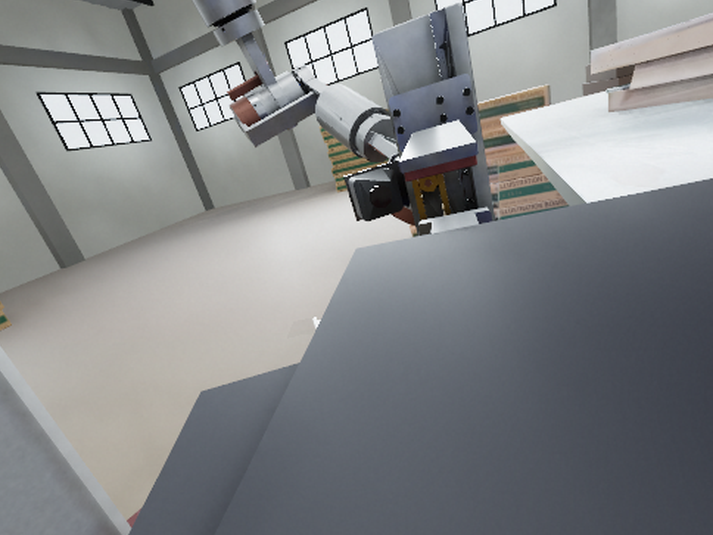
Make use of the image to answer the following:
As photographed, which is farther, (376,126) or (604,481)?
(376,126)

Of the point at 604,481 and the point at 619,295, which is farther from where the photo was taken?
the point at 619,295

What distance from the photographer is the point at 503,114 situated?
1552mm

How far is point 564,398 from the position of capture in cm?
4.1

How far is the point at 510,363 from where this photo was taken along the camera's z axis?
0.049m

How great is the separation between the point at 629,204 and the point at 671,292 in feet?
0.155

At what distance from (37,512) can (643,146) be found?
70.7 cm

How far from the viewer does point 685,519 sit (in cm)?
2.8

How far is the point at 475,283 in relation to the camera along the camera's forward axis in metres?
0.072

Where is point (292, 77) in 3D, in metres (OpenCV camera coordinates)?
(-0.103, -0.312, 0.542)

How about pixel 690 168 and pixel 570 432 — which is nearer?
pixel 570 432

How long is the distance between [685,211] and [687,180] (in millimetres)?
204

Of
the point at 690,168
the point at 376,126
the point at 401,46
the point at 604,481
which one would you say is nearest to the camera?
the point at 604,481

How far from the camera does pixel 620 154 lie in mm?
320

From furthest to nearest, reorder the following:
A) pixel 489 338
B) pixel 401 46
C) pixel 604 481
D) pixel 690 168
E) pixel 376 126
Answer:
pixel 376 126, pixel 690 168, pixel 401 46, pixel 489 338, pixel 604 481

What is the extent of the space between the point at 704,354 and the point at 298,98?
0.600 meters

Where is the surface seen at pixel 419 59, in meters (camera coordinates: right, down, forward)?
(0.031, -0.102, 0.159)

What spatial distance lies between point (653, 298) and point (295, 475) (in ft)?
0.192

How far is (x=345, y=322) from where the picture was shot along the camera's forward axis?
0.072 metres

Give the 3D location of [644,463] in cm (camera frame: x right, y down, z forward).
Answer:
(2.7, 1.8, 3.2)

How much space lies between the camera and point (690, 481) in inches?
1.19

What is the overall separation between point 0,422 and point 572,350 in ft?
1.591

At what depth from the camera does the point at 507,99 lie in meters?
1.520
